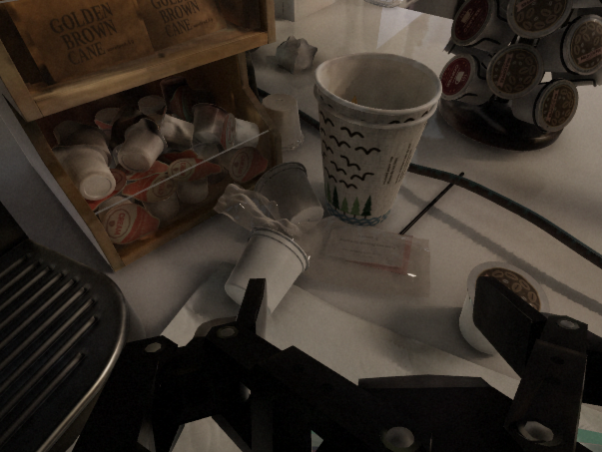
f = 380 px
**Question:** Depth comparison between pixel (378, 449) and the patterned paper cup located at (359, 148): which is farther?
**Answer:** the patterned paper cup located at (359, 148)

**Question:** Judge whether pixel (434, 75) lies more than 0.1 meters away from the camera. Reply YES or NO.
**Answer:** YES

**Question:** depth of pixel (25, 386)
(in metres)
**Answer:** about 0.202 meters

